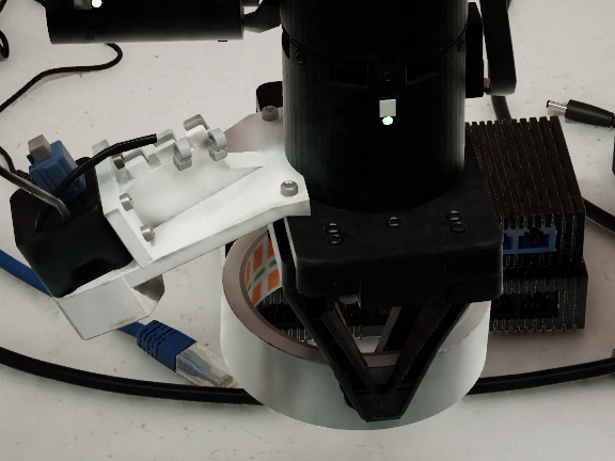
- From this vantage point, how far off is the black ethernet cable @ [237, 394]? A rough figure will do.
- 1.3 m
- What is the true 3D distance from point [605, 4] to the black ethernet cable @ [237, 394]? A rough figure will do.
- 0.3 m
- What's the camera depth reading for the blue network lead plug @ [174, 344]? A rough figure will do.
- 1.3 m
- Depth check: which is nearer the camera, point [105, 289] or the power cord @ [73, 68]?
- Point [105, 289]
